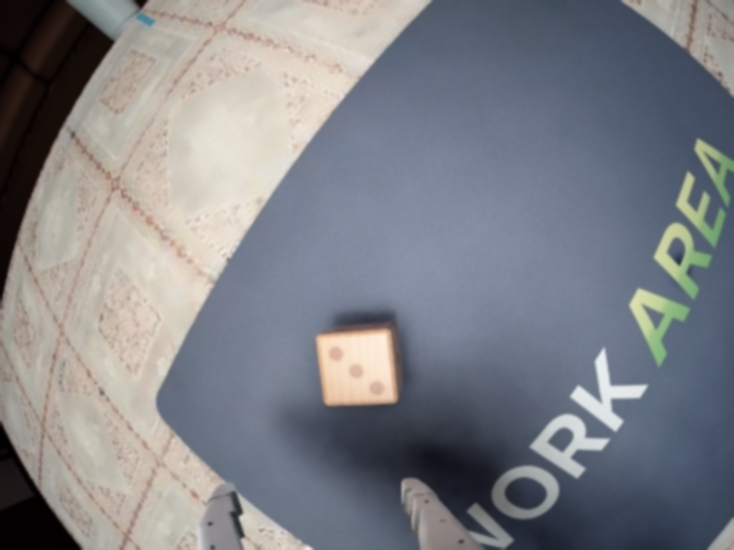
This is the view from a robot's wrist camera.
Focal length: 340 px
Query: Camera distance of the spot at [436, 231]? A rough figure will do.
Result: about 15 cm
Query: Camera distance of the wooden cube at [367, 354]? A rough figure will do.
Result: about 12 cm
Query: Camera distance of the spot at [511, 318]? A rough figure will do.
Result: about 14 cm
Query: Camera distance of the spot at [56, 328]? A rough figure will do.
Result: about 21 cm
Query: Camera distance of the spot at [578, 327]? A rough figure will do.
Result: about 14 cm
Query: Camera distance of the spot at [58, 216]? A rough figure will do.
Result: about 21 cm
